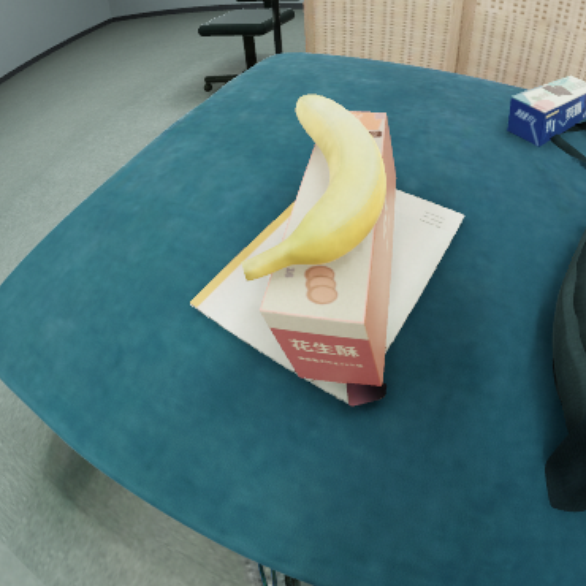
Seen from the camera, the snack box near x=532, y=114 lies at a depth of 379 mm.
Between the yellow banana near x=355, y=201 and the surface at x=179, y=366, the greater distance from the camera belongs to the surface at x=179, y=366.
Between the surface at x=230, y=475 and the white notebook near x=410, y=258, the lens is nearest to the surface at x=230, y=475.
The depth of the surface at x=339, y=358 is 225 mm.
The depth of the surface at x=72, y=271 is 345 mm.
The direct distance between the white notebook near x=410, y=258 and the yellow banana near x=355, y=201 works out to 128 mm.
